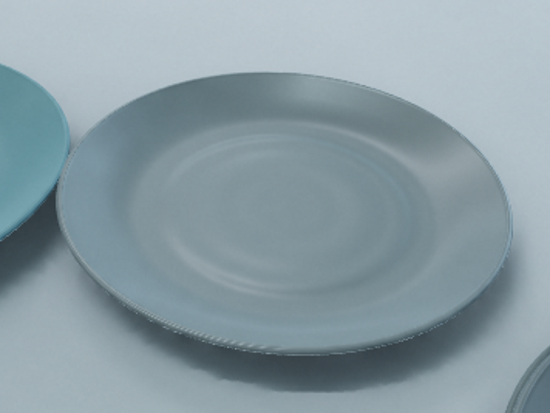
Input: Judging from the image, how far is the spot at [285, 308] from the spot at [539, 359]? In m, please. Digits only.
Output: 0.089
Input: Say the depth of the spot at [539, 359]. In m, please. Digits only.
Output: 0.247
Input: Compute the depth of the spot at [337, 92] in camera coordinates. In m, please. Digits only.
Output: 0.382
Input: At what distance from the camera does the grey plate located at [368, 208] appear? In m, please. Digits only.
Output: 0.326
